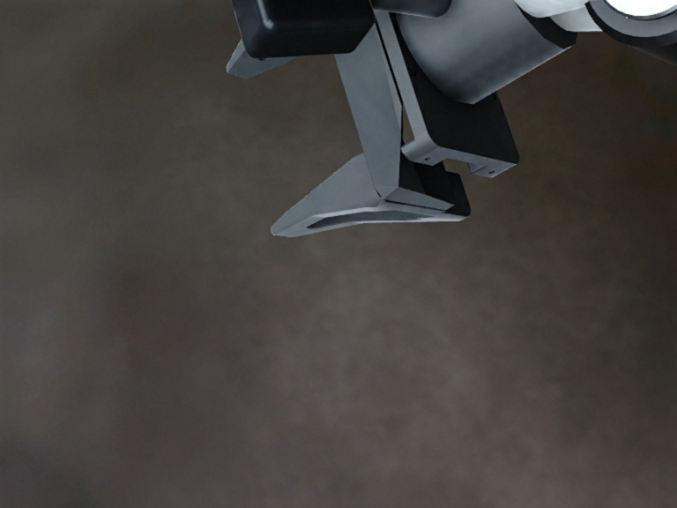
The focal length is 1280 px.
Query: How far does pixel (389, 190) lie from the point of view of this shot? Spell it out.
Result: forty-seven centimetres
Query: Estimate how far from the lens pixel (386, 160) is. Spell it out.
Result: forty-seven centimetres
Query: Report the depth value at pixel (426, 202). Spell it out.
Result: forty-nine centimetres
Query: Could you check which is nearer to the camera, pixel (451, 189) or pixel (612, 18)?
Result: pixel (612, 18)
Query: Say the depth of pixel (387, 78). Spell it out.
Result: forty-eight centimetres
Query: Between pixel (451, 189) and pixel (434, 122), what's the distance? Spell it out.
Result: five centimetres
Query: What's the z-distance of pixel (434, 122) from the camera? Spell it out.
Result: forty-seven centimetres
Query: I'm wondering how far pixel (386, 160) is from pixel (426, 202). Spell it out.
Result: three centimetres
